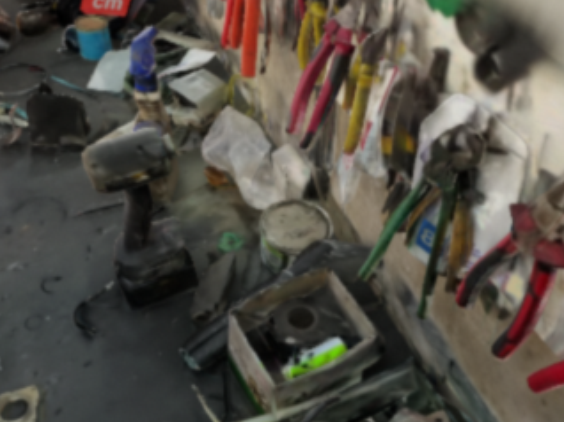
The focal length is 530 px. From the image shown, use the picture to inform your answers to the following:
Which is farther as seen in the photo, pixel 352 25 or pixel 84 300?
pixel 84 300

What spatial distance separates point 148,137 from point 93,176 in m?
0.072

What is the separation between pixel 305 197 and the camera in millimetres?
769

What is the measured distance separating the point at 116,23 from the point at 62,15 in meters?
0.143

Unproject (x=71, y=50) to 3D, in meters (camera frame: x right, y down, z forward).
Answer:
(-0.463, -0.356, 1.173)

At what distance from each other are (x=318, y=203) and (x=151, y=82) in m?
0.301

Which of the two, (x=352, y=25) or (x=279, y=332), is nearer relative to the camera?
(x=352, y=25)

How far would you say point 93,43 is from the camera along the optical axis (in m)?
1.151

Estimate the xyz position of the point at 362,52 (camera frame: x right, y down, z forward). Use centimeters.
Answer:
(7.4, -14.6, 48.1)

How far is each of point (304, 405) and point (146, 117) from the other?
1.571 feet

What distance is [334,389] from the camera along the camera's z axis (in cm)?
62.6

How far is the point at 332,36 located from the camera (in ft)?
1.744

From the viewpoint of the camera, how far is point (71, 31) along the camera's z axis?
114.1 cm

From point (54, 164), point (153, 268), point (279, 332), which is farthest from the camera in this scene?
point (54, 164)

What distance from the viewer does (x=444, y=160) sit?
0.410 metres

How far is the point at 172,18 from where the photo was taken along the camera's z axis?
127.9 cm

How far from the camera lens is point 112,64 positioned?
1131mm
